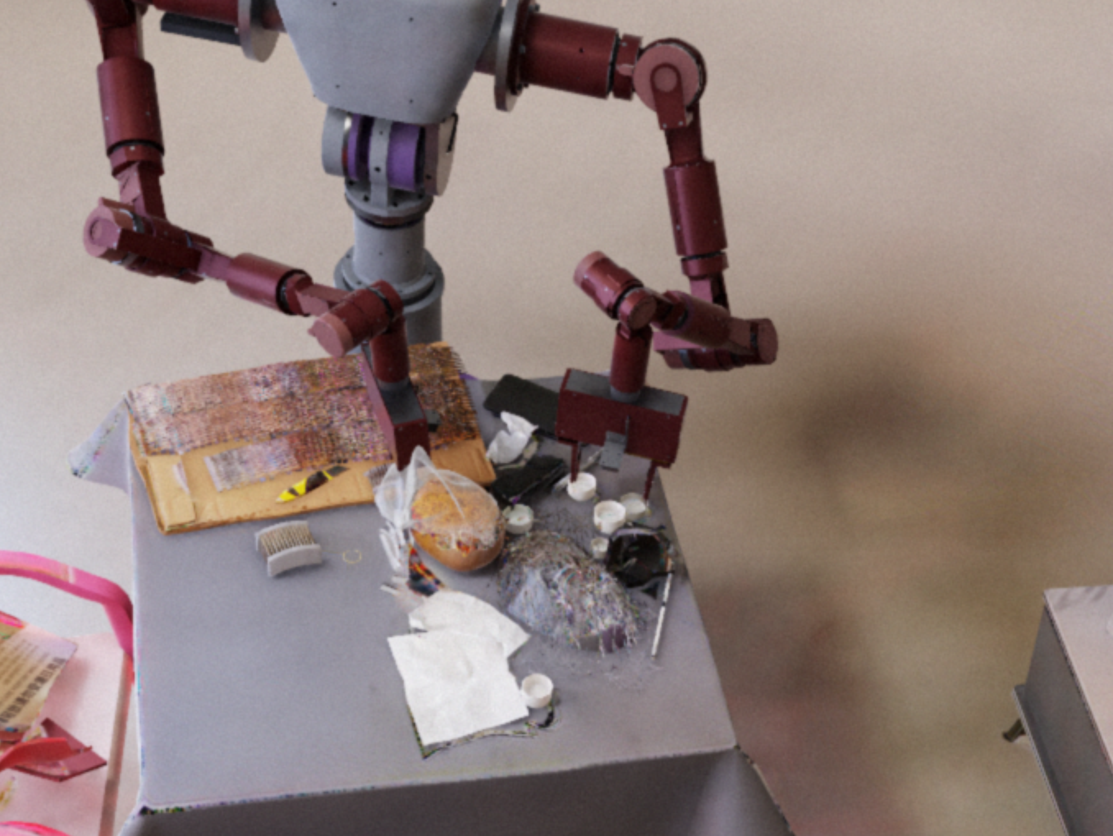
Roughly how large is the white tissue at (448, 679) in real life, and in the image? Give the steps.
Physical size: about 13.3 cm
Opposite edges: (405, 693), (507, 661)
Size in pixels = sqrt((507 - 405)^2 + (693 - 661)^2) = 107 px
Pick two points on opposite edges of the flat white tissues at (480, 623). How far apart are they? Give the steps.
Physical size: about 14.2 cm
Opposite edges: (422, 604), (526, 639)
Size in pixels = sqrt((526 - 422)^2 + (639 - 604)^2) = 110 px
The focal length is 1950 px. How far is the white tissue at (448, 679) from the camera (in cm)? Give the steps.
Distance = focal length * physical size / size in pixels = 1950 * 13.3 / 107 = 242.4 cm
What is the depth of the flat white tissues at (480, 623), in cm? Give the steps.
Distance = focal length * physical size / size in pixels = 1950 * 14.2 / 110 = 251.7 cm
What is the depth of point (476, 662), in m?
2.460
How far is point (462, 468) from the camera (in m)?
2.668
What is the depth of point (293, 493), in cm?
258.6
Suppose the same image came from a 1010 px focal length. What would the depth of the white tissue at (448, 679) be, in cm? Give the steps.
Distance = focal length * physical size / size in pixels = 1010 * 13.3 / 107 = 125.5 cm
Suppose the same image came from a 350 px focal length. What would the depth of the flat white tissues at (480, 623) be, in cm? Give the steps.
Distance = focal length * physical size / size in pixels = 350 * 14.2 / 110 = 45.2 cm
